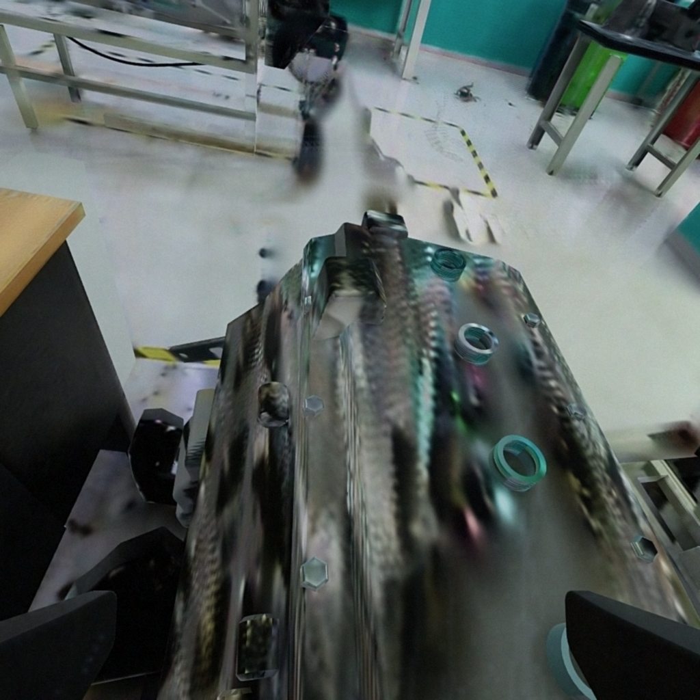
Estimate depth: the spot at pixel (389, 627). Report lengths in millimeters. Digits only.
148
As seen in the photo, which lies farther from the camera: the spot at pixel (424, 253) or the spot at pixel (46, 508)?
spot at pixel (46, 508)
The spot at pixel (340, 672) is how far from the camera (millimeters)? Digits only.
148
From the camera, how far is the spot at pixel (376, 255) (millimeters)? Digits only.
303
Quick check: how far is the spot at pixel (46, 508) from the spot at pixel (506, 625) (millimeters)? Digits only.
790
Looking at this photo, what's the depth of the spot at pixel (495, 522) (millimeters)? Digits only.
191
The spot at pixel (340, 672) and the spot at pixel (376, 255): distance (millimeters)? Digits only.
245
